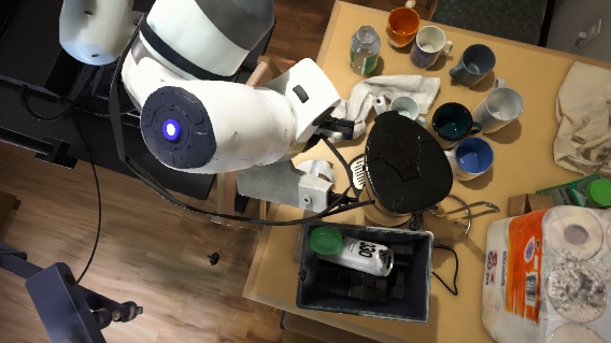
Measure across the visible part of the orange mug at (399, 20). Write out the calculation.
Physical span ≈ 8.9 cm
Opposite edges: (389, 15), (417, 29)
Span in pixels = √((417 − 389)² + (29 − 15)²) = 31 px
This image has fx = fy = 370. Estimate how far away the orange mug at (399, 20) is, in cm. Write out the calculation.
Distance from the camera = focal length × physical span / span in pixels = 370 × 8.9 / 31 = 106.2 cm
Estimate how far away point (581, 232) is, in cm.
69.1
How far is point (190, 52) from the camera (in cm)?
34.0
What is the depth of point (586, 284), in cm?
67.2
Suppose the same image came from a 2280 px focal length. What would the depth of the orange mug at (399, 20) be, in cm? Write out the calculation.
Distance from the camera = focal length × physical span / span in pixels = 2280 × 8.9 / 31 = 654.6 cm
